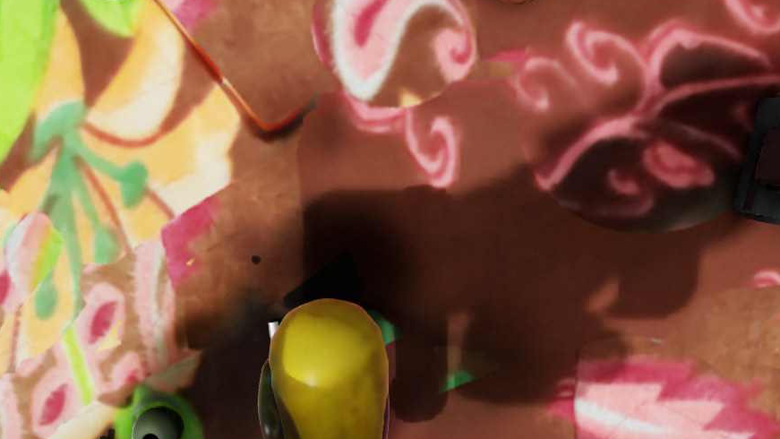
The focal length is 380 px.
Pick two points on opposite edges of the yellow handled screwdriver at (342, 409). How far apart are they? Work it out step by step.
Actual size ≈ 3.7 cm
Opposite edges: (257, 409), (389, 409)
Size in pixels = 389 - 257 = 132 px
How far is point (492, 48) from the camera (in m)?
0.194
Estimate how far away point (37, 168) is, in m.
0.197
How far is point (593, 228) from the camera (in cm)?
20.1
